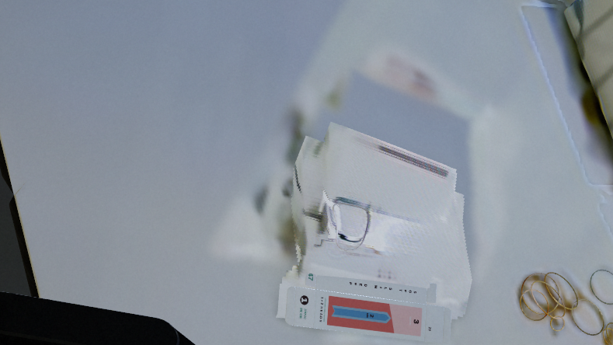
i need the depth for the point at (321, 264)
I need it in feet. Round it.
6 ft
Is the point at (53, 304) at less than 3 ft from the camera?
no
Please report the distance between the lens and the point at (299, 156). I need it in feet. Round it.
6 ft
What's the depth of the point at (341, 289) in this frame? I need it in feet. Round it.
6 ft
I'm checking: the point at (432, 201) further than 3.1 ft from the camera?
yes
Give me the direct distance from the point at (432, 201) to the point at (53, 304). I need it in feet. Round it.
3 ft
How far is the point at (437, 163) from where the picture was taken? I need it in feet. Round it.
6 ft
